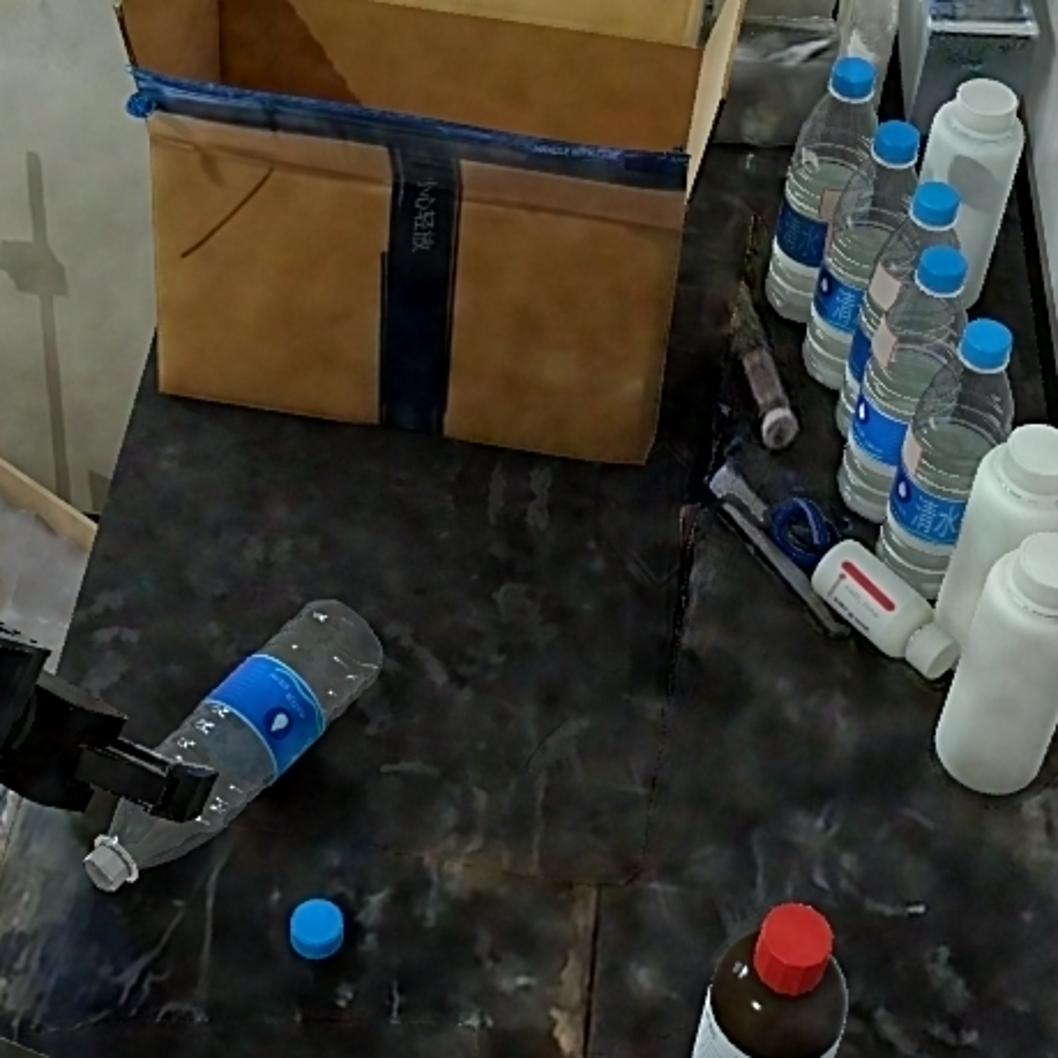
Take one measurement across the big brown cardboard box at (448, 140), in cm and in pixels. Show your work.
Physical size ~ 34.4 cm
Edges: (138, 92), (698, 180)
Apparent size = sqrt((698 - 138)**2 + (180 - 92)**2) = 567 px
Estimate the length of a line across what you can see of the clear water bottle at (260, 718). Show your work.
Physical size ~ 21.9 cm
Edges: (93, 882), (363, 620)
Apparent size = sqrt((363 - 93)**2 + (882 - 620)**2) = 376 px
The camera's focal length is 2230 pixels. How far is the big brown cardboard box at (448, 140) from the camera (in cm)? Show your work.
Distance = focal length * physical size / apparent size = 2230 * 34.4 / 567 = 135.3 cm
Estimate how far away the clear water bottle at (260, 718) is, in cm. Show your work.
Distance = focal length * physical size / apparent size = 2230 * 21.9 / 376 = 129.9 cm
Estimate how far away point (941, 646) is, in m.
1.417
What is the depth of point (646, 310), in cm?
145.5
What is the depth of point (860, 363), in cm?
154.2
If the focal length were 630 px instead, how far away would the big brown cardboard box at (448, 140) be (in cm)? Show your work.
Distance = focal length * physical size / apparent size = 630 * 34.4 / 567 = 38.2 cm
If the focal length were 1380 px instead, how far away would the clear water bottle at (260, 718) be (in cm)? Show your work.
Distance = focal length * physical size / apparent size = 1380 * 21.9 / 376 = 80.4 cm
